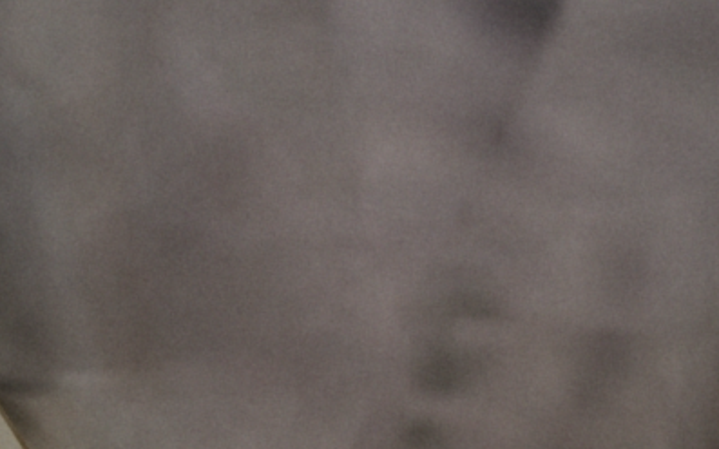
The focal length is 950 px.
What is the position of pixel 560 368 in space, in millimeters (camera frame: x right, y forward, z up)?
(15, 70, -11)

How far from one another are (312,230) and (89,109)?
17 mm

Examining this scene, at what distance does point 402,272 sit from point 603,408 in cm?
1.8

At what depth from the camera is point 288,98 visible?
0.211 ft

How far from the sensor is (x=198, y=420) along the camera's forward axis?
7.7cm

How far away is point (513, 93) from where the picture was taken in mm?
62

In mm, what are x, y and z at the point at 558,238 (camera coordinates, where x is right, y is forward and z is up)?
(14, 65, -1)

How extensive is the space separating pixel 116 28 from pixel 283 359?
1.11 inches

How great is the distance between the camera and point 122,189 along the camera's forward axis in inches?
2.61

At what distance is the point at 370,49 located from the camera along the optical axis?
0.206 ft

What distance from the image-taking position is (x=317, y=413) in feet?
0.25

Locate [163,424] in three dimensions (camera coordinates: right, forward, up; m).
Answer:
(-0.016, 0.077, -0.016)

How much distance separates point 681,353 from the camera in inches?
2.58

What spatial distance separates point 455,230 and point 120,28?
2.6cm

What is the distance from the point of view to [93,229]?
6.8 cm

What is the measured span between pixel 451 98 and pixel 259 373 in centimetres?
2.7

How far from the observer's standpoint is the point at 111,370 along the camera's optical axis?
0.07m
